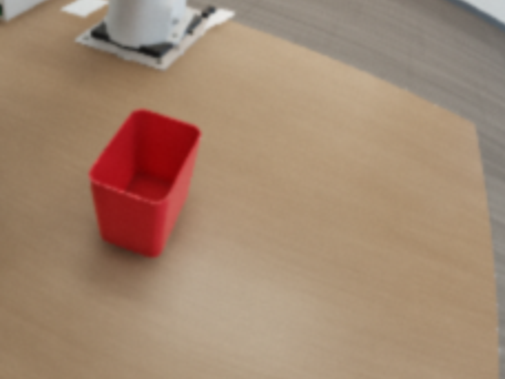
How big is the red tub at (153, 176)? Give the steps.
Physical span ≈ 17.5 cm
Opposite edges: (115, 245), (163, 115)
Span in the image = √((163 - 115)² + (245 - 115)²) = 139 px
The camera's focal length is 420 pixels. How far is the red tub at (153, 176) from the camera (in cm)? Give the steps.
Distance = focal length × physical span / span in the image = 420 × 17.5 / 139 = 52.9 cm
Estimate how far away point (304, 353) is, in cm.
48.0
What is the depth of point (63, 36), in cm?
74.1
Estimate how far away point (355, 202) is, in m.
0.667
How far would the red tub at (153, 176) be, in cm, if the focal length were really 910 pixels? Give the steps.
Distance = focal length × physical span / span in the image = 910 × 17.5 / 139 = 114.6 cm
